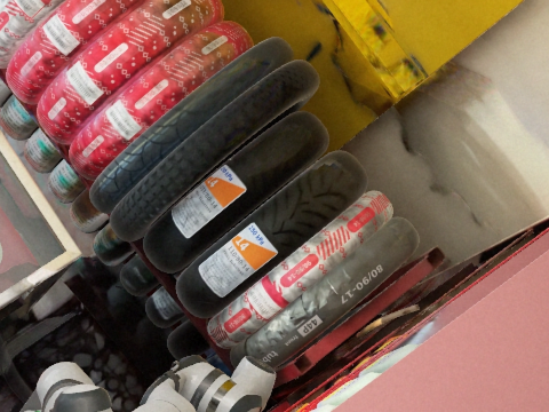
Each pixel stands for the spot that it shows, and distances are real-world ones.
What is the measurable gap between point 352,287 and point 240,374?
50.6 centimetres

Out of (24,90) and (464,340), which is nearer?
(464,340)

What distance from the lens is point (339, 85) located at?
4726mm

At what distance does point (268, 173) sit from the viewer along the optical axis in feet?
14.11

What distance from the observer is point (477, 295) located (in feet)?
13.10

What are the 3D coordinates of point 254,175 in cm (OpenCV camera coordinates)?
(-4.4, -6.7, 429.3)

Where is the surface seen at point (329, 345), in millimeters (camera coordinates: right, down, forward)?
(122, 306, 4312)

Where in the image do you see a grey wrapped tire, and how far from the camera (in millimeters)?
(367, 261), 4297 millimeters

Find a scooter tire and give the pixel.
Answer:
(281, 220)

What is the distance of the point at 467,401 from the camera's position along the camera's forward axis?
3.54 m

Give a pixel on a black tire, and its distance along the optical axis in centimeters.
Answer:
(244, 71), 426.1 centimeters

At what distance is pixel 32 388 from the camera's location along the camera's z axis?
5050mm

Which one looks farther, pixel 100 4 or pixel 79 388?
pixel 100 4

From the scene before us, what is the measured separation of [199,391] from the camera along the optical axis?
381.6 centimetres

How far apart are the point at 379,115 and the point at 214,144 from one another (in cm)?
59.7

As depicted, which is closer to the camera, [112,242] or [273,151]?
[273,151]

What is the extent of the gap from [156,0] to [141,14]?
0.05 meters

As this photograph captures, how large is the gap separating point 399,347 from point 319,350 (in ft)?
1.32

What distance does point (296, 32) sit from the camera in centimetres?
474.1

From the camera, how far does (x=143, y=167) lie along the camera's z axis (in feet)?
13.93
